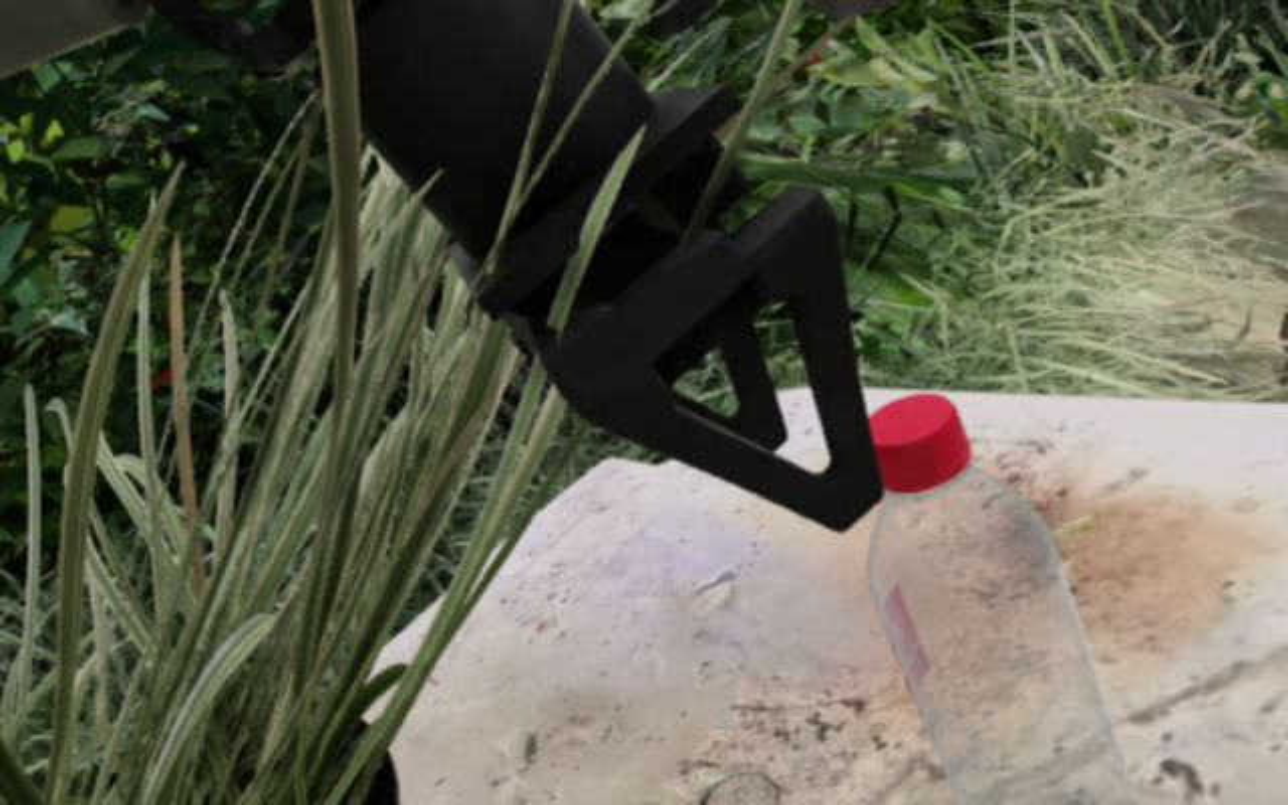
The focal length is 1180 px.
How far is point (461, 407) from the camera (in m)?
0.389
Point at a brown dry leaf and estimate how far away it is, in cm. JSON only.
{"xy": [178, 365], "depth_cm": 46.1}
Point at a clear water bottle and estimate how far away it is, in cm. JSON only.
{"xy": [983, 649], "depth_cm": 37.6}
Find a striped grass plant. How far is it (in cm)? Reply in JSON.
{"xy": [335, 737], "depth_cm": 36.6}
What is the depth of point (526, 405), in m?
0.254
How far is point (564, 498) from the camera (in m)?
0.876
